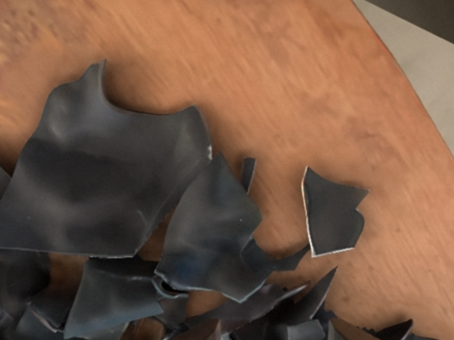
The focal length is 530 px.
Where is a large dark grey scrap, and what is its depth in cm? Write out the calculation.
Pixel: (91, 157)
Edges: (25, 144), (165, 218)
Span in pixels = √((165 - 25)² + (218 - 144)²) = 158 px
Real span ≈ 7.2 cm
Distance from the camera = focal length × real span / span in pixels = 530 × 7.2 / 158 = 24.2 cm
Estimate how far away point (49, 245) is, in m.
0.26
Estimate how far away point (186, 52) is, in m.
0.23
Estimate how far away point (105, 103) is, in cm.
22.9
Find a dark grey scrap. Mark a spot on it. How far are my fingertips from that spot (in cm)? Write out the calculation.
Where the fingertips would meet: at (274, 327), depth ≈ 18.6 cm
Dark grey scrap: at (338, 228), depth ≈ 25.3 cm
Forward = object depth - fingertip depth = 25.3 - 18.6 = 6.7 cm
Right of the fingertips ≈ 3.1 cm
Down from the fingertips ≈ -3.6 cm
Straight-line distance = √(forward² + right² + down²) = √(6.7² + 3.1² + (-3.6)²) = 8.2 cm
